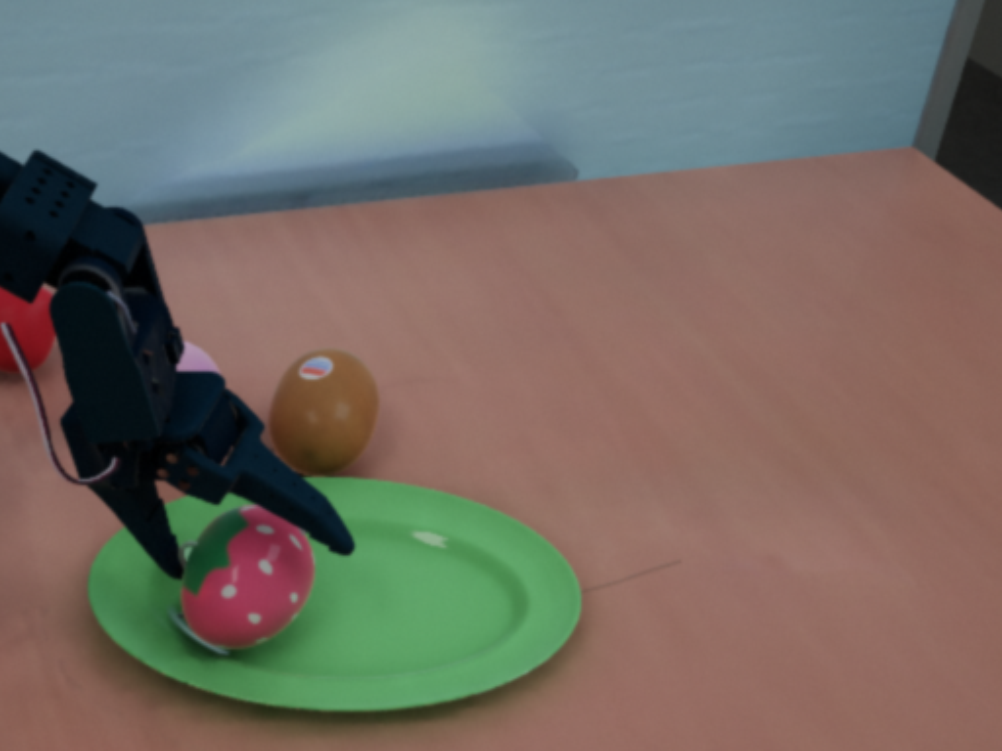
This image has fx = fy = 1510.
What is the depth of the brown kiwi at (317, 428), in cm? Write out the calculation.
True size ~ 7.1 cm
Endpoints: (303, 473), (344, 350)
Apparent size = sqrt((344 - 303)**2 + (473 - 350)**2) = 130 px
Depth = focal length * true size / apparent size = 1510 * 7.1 / 130 = 82.5 cm
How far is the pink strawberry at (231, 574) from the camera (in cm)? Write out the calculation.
True size ~ 5.7 cm
Endpoints: (199, 534), (279, 633)
Apparent size = sqrt((279 - 199)**2 + (633 - 534)**2) = 127 px
Depth = focal length * true size / apparent size = 1510 * 5.7 / 127 = 67.8 cm
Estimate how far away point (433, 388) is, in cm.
86.8
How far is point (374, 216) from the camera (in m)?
1.035
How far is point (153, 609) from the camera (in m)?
0.696
